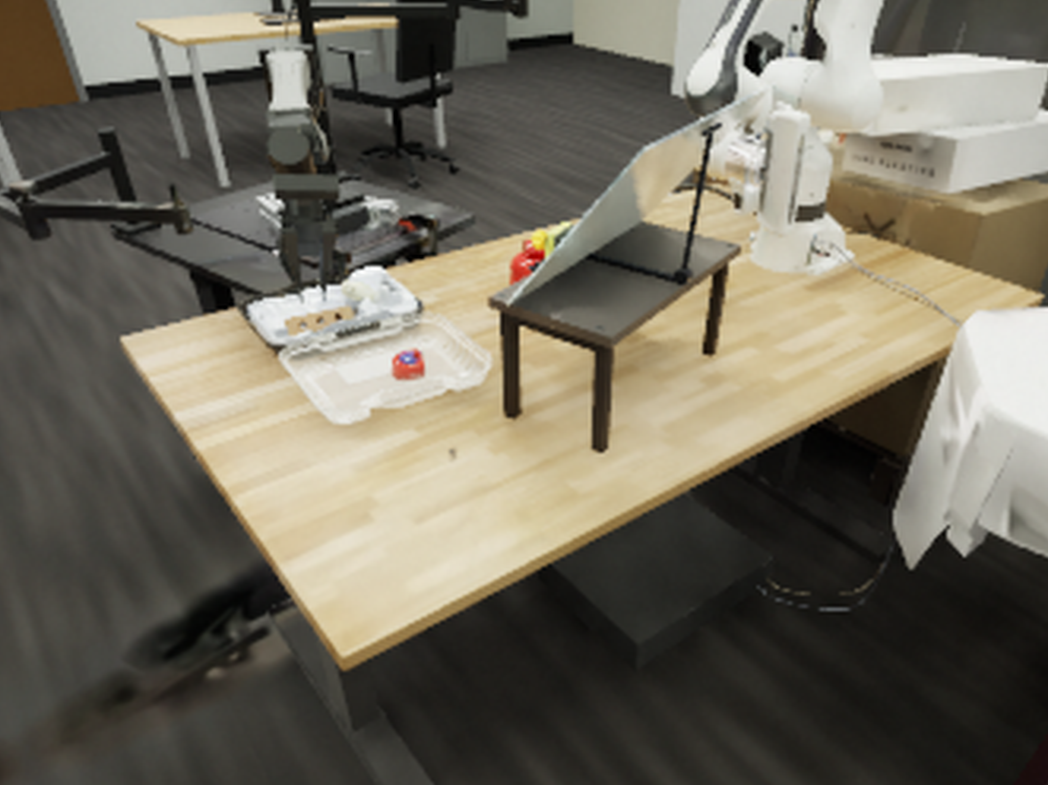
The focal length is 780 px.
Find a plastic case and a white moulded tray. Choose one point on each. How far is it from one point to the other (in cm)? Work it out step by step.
Plastic case: at (346, 362), depth ≈ 131.4 cm
White moulded tray: at (267, 324), depth ≈ 133.9 cm
Offset in the image plane ≈ 15.9 cm
Depth offset = 133.9 − 131.4 = 2.5 cm
Total distance = √(offset in the image plane² + depth offset²) = √(15.9² + 2.5²) = 16.1 cm
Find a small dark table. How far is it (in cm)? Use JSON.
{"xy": [561, 311], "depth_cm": 105.4}
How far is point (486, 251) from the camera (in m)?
1.74
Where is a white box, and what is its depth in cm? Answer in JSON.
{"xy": [967, 90], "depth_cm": 173.0}
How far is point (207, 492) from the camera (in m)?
2.20
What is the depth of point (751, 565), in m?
1.86
